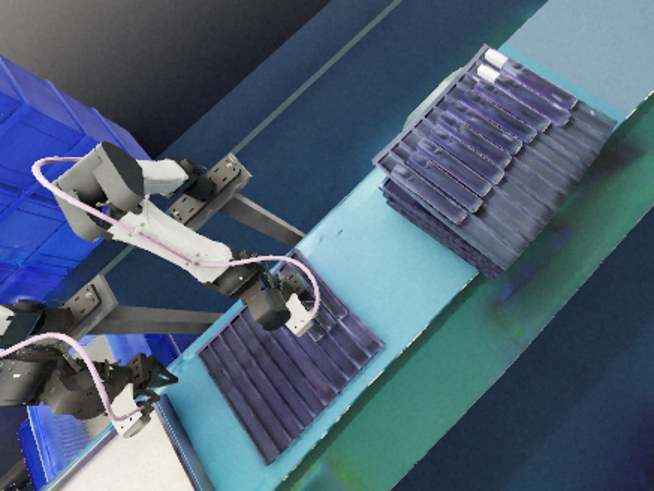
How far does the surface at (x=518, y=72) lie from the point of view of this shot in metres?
0.66
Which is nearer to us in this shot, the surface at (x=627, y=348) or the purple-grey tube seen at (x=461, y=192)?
purple-grey tube seen at (x=461, y=192)
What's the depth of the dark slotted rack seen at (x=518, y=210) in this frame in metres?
0.63
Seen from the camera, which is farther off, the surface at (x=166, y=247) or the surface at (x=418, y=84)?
surface at (x=418, y=84)
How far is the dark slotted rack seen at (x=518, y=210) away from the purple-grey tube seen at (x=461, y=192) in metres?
0.12
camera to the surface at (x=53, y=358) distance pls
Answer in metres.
0.68
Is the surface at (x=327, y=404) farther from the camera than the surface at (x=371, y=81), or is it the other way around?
surface at (x=371, y=81)
